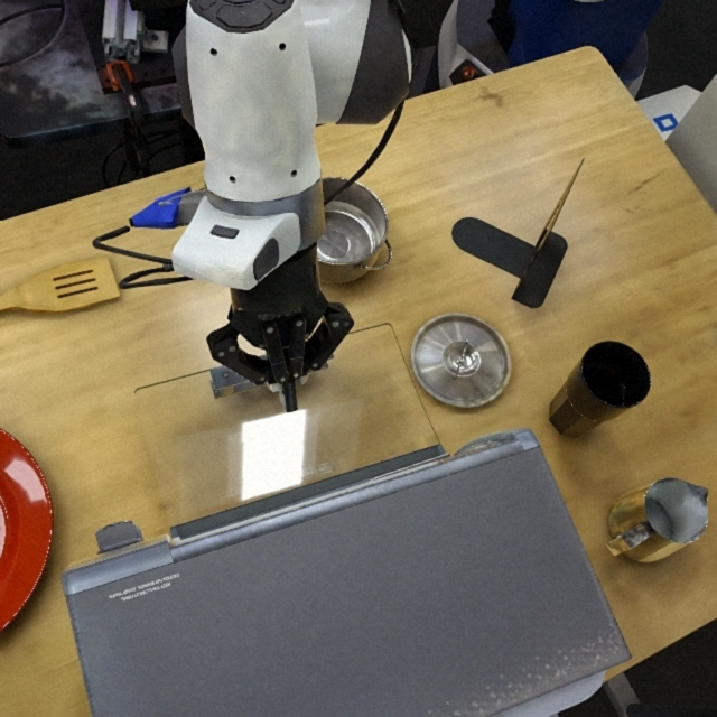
Prompt: camera to the wooden spatula seen at x=61, y=283 distance pls
Report lengths in mm.
Response: 931 mm.

Prompt: how far away is the black cup seen at x=611, y=378 from the camera in this shot
Report lengths in mm.
Response: 900 mm.

Prompt: Estimate depth: the silver metal lid seen at x=482, y=368. Report lengths in mm.
Response: 960 mm.

Prompt: Please tell me the depth of the black bookend seen at x=502, y=251 as seen from the camera. Report lengths in mm.
Response: 1035 mm.

